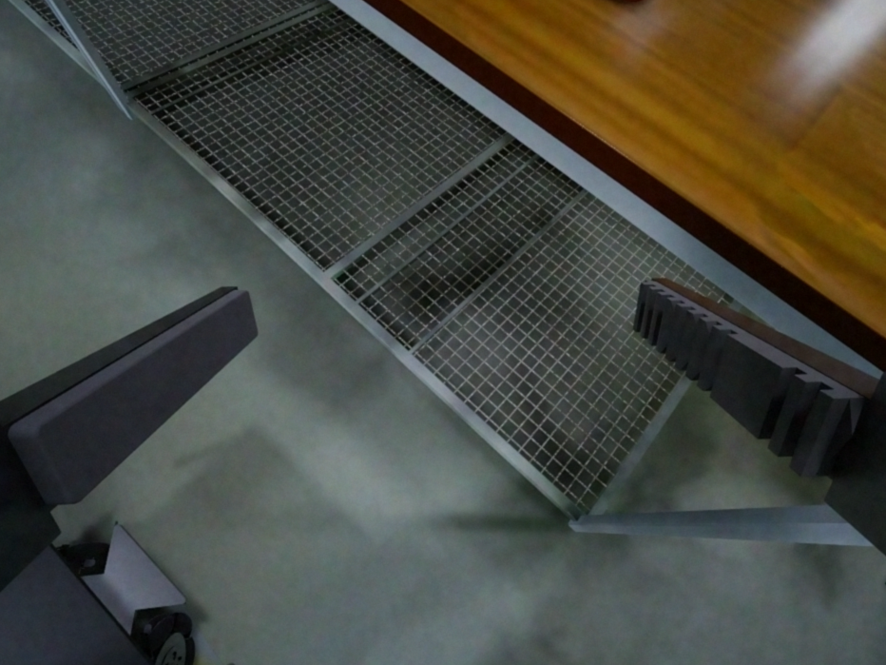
pointing at the spot at pixel 630,182: required horizontal and vertical move
About 124 millimetres right and 20 millimetres up.

Which way should you move, and how far in each direction, so you point directly at the spot at pixel 800,136?
Slide 257 millimetres right and 49 millimetres up.

How far ahead of your fingertips is the spot at pixel 800,136, counting only the way the gripper faces?
Around 224 millimetres to go.

Determine the axial distance between the fingertips and the spot at pixel 630,182.
194 millimetres.

